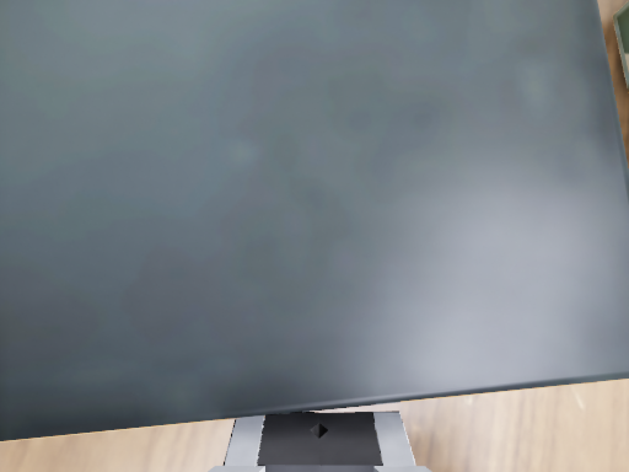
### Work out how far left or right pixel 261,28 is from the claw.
1 centimetre to the left.

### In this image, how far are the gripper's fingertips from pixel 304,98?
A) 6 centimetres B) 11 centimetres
A

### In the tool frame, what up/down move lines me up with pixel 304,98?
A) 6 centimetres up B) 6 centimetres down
A

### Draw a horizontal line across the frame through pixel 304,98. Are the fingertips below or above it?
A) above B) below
B

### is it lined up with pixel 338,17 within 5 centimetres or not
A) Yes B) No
B

